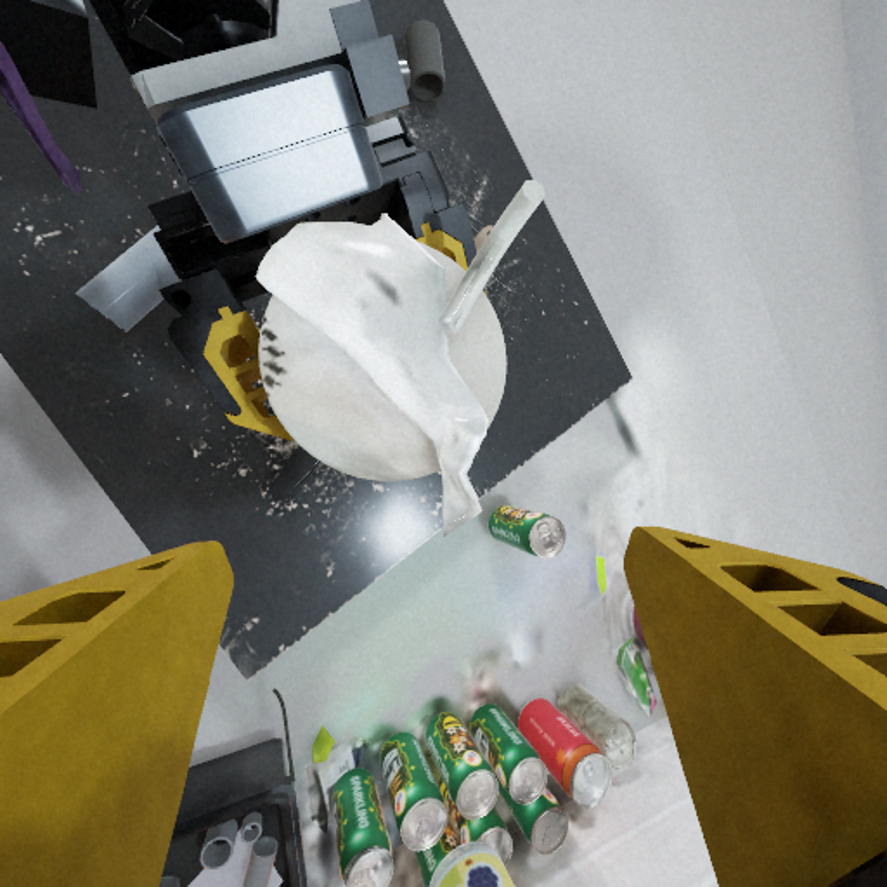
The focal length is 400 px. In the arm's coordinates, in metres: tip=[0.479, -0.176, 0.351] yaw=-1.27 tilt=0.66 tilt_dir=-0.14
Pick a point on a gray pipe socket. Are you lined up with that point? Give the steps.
Gray pipe socket: at (427, 54)
Where the gripper would land if lowered vertically: (334, 483)
Gap right in the picture: about 0.079 m
Gap up in the picture: about 0.363 m
Picture right, in the arm's axes = (cos(yaw), sin(yaw)) = (cos(-1.27), sin(-1.27)) = (0.296, -0.955)
Picture up, in the arm's axes = (-sin(yaw), cos(yaw)) = (0.955, 0.296)
Move = gap right * picture right + gap up * picture up = 0.079 * (0.296, -0.955) + 0.363 * (0.955, 0.296) = (0.370, 0.032) m
New position = tip + move = (0.479, -0.176) + (0.370, 0.032) = (0.849, -0.144) m
Length of the move = sqrt(0.370^2 + 0.032^2) = 0.371 m
Lined up (within 0.02 m)? 0.371 >= 0.02, so no
